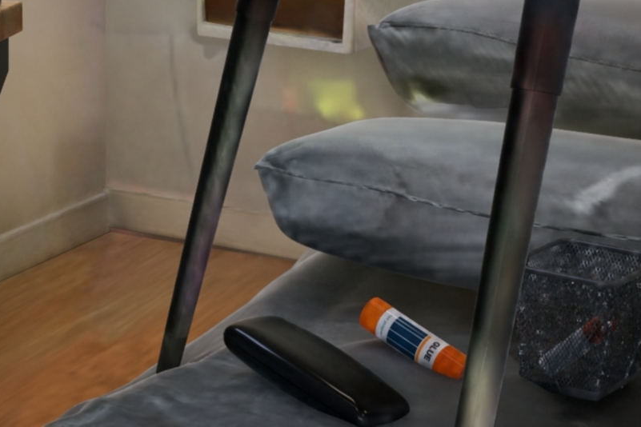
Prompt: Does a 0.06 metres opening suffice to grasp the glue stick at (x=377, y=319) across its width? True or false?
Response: true

